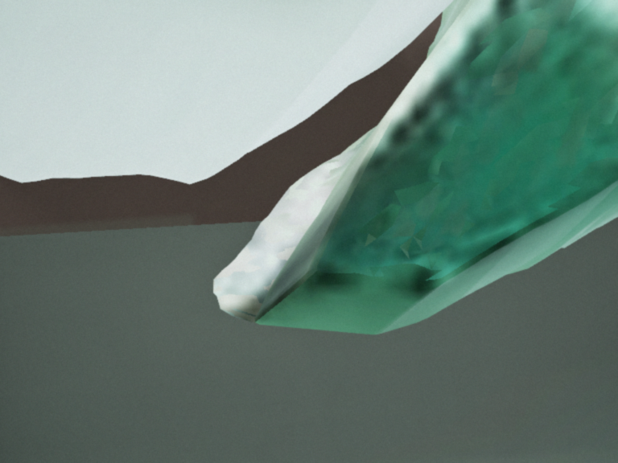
Given the point at (341, 365) and the point at (450, 293), the farther one from the lens is the point at (341, 365).
Given the point at (74, 131) and the point at (492, 288), the farther one from the lens is the point at (492, 288).
Straight-line distance, the point at (341, 365) to the point at (574, 221): 10.3 centimetres.
The z-distance from the camera to the point at (75, 283) is 48.2 centimetres.
The z-distance from the camera to the point at (74, 215) is 46.9 centimetres.
